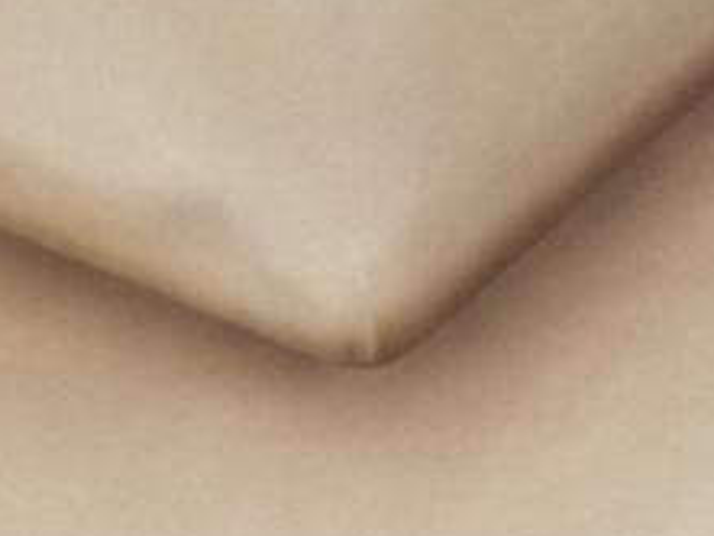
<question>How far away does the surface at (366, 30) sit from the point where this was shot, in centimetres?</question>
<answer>About 50.0 centimetres.</answer>
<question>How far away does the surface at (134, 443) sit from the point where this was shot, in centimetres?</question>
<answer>About 51.5 centimetres.</answer>
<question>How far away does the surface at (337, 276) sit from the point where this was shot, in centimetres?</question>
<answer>About 51.4 centimetres.</answer>
